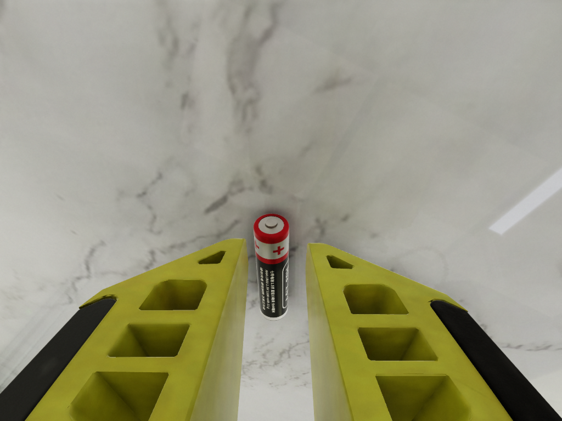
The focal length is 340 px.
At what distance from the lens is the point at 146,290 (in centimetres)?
6.6

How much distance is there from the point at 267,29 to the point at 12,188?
0.119m

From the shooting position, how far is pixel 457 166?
0.077 m

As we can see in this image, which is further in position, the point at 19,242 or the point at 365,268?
the point at 19,242

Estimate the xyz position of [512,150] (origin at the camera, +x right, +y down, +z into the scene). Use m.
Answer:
(0.049, -0.013, 0.071)

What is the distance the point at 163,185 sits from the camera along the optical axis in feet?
0.348

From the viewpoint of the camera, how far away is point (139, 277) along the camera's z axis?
0.230 ft

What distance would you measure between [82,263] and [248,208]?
0.320 ft

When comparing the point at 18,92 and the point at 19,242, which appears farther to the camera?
the point at 19,242

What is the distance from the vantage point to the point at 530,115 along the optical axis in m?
0.066

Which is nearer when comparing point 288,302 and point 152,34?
point 152,34

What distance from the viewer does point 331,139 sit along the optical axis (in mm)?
81

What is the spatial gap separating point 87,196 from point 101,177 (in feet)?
0.046

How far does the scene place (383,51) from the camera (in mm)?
66

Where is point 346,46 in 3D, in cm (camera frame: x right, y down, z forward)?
(1.3, -3.2, 6.7)

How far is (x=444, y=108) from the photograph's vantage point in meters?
0.070

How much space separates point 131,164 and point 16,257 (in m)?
0.111
